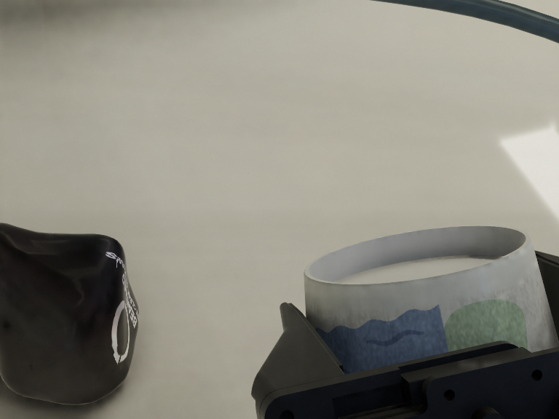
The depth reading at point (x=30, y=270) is 60.4cm.
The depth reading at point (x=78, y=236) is 62.0cm.
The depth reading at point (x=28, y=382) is 61.2cm.
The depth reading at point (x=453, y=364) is 39.5cm.
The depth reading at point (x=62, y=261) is 61.0cm.
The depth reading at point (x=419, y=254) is 49.4cm.
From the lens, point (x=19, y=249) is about 60.8cm away.
